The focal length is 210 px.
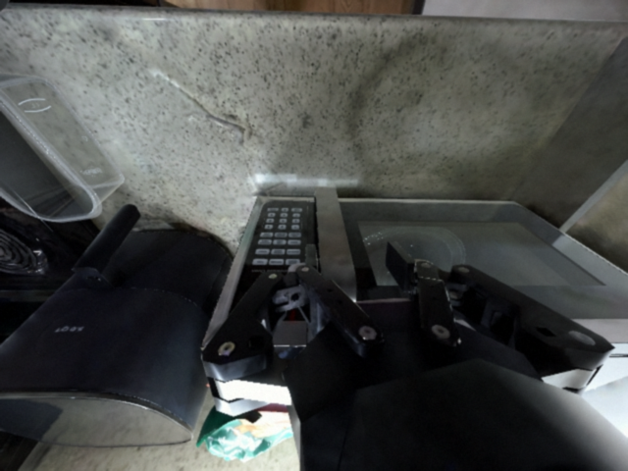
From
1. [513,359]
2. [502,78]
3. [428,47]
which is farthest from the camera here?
[502,78]

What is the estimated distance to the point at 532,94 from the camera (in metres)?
0.299

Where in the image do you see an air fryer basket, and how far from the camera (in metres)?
(115, 245), 0.319 metres

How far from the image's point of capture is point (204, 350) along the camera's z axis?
7.1 cm

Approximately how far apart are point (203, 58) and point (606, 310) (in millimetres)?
529

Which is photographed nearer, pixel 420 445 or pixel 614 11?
pixel 420 445

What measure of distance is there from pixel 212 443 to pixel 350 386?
371 mm

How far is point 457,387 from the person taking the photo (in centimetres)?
3.8

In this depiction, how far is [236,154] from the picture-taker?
0.343 meters

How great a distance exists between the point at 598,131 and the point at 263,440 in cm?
63.5

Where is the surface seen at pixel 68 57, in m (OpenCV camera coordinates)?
(-0.314, -0.227, 0.262)

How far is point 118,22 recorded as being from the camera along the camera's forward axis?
24.3 cm

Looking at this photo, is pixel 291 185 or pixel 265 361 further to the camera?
pixel 291 185

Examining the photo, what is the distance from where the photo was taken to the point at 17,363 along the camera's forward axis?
0.240 metres

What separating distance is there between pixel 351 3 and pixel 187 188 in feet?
3.364

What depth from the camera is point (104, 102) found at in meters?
0.293

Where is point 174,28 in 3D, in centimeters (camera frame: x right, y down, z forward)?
(-16.9, -24.9, 24.8)

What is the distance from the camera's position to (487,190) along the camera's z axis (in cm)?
39.7
